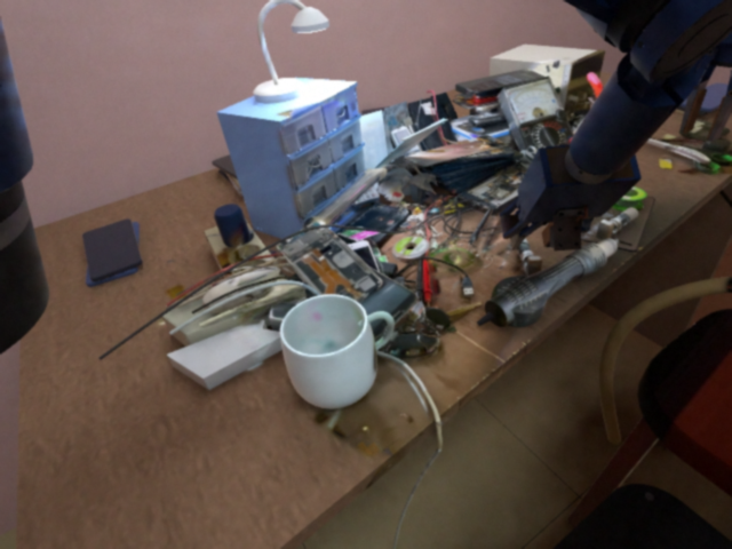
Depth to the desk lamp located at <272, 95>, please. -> 24 inches.
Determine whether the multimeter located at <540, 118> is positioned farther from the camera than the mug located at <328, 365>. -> Yep.
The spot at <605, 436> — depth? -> 46 inches.
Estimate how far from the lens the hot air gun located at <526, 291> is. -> 20 inches.
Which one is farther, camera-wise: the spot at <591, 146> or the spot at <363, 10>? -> The spot at <363, 10>.
